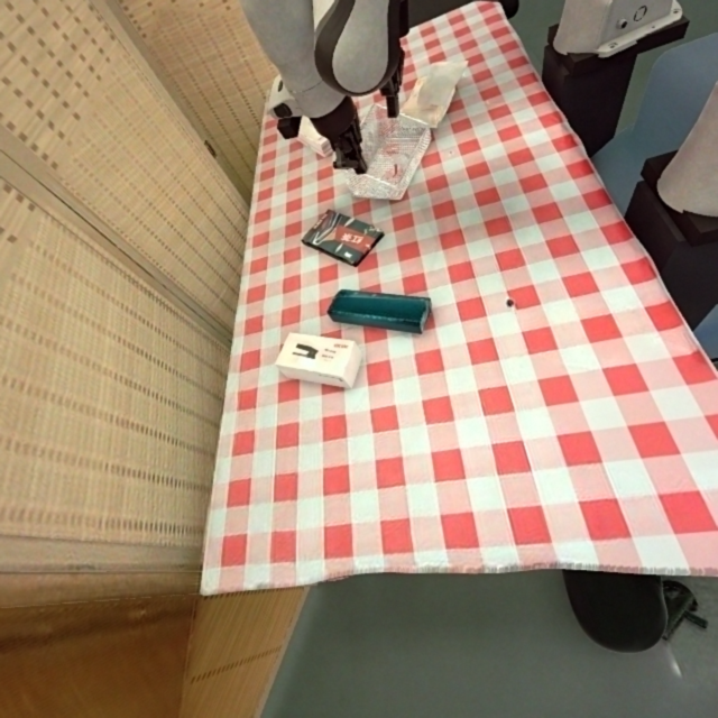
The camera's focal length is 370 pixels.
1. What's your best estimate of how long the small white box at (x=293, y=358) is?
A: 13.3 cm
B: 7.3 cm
A
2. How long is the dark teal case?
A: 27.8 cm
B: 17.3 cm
B
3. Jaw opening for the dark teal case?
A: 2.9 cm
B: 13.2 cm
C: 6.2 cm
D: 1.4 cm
C
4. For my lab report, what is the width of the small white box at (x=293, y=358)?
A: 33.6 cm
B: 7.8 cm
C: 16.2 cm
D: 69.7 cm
B
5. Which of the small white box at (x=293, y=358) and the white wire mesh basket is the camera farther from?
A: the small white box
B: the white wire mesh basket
B
